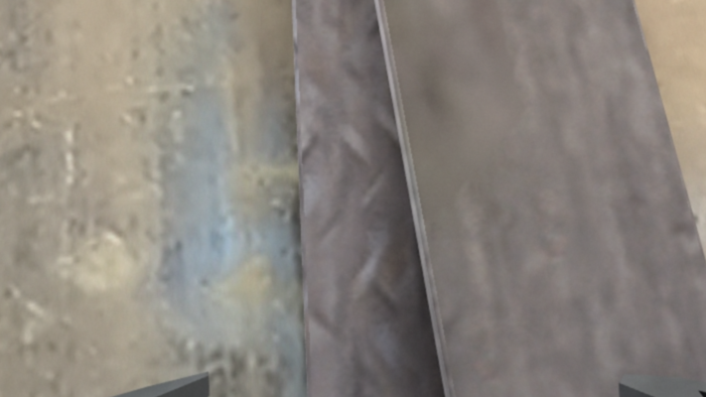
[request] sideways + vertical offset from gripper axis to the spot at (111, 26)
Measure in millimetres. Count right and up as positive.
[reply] [-108, 85]
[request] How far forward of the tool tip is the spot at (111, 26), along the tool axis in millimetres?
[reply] 108
